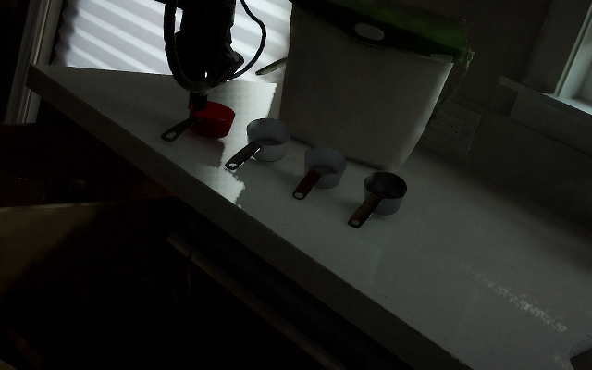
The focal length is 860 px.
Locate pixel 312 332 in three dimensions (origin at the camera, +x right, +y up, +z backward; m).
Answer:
(0.017, -0.159, -0.926)

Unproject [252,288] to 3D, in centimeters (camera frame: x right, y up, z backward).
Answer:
(-5.0, -11.8, -98.5)

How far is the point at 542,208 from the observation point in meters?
1.384

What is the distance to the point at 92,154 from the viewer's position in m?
1.319

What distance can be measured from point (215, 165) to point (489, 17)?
63.4 centimetres

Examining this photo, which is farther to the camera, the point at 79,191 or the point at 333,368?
the point at 79,191

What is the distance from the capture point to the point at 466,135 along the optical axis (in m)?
1.480

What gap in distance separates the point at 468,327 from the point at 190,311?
36.5cm

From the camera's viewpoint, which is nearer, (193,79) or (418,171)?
(193,79)

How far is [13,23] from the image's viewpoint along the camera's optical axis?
8.045 ft

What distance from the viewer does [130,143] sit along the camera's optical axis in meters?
1.106

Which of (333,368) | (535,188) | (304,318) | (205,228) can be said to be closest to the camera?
(333,368)

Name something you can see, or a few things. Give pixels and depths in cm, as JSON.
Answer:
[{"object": "metal measuring cup", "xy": [265, 143], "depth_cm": 118.8}]

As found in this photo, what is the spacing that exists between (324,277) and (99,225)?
0.312 meters

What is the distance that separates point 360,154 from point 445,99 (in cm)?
19.0

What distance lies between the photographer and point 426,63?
122.4 centimetres

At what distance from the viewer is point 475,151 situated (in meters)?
1.474

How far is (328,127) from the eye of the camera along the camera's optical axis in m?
1.284
